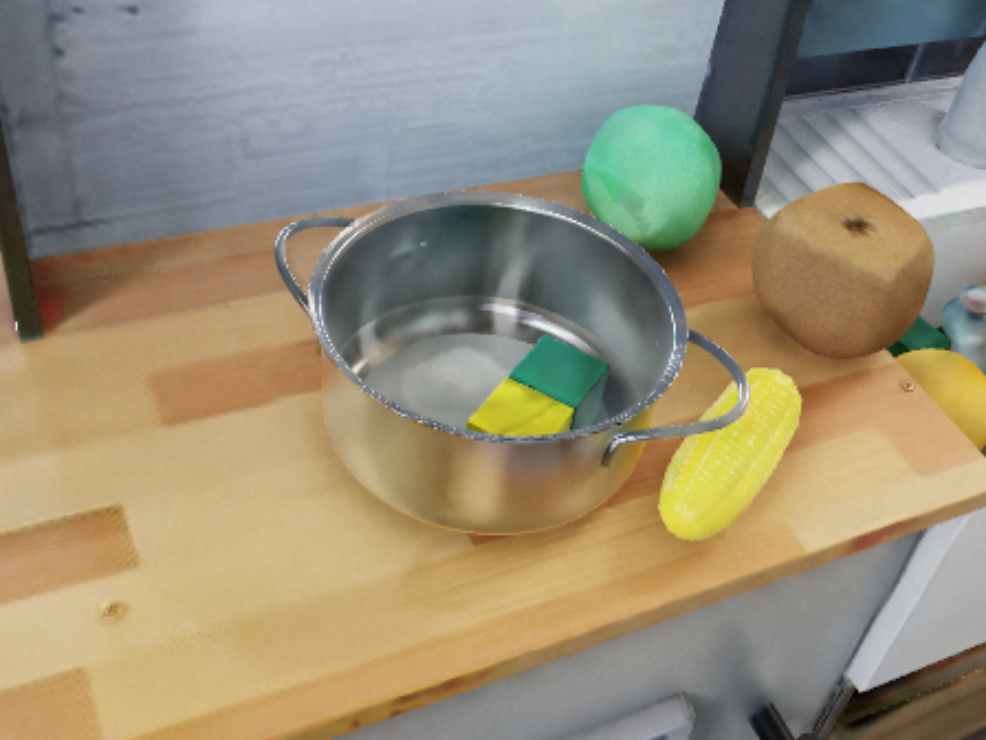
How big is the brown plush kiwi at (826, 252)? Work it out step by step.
Actual size ≈ 7.7 cm
Edge pixels: (781, 207), (906, 332)
Size in pixels = √((906 - 781)² + (332 - 207)²) = 177 px
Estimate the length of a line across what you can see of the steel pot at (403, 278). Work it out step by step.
Actual size ≈ 13.7 cm
Edge pixels: (321, 405), (679, 297)
Size in pixels = √((679 - 321)² + (405 - 297)²) = 374 px
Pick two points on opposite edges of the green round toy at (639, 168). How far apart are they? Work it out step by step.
Actual size ≈ 6.2 cm
Edge pixels: (592, 145), (712, 205)
Size in pixels = √((712 - 592)² + (205 - 145)²) = 134 px
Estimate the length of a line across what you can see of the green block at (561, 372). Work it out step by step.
Actual size ≈ 3.4 cm
Edge pixels: (532, 348), (598, 404)
Size in pixels = √((598 - 532)² + (404 - 348)²) = 87 px
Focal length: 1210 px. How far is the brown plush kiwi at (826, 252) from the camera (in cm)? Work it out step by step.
Depth = focal length · actual size / size in pixels = 1210 · 7.7 / 177 = 52.6 cm
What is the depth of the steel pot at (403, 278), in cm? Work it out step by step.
Depth = focal length · actual size / size in pixels = 1210 · 13.7 / 374 = 44.3 cm
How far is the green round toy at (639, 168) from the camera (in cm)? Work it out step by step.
Depth = focal length · actual size / size in pixels = 1210 · 6.2 / 134 = 56.0 cm
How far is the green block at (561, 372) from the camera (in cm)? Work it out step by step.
Depth = focal length · actual size / size in pixels = 1210 · 3.4 / 87 = 47.3 cm
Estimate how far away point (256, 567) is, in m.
0.413
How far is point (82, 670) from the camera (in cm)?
37.6
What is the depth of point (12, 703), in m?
0.365
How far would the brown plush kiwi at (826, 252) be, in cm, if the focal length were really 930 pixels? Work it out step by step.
Depth = focal length · actual size / size in pixels = 930 · 7.7 / 177 = 40.5 cm
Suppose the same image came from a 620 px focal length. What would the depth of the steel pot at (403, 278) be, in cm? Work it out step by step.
Depth = focal length · actual size / size in pixels = 620 · 13.7 / 374 = 22.7 cm
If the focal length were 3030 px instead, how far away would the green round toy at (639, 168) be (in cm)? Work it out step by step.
Depth = focal length · actual size / size in pixels = 3030 · 6.2 / 134 = 140.2 cm
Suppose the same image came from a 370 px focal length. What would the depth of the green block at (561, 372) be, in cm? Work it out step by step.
Depth = focal length · actual size / size in pixels = 370 · 3.4 / 87 = 14.5 cm
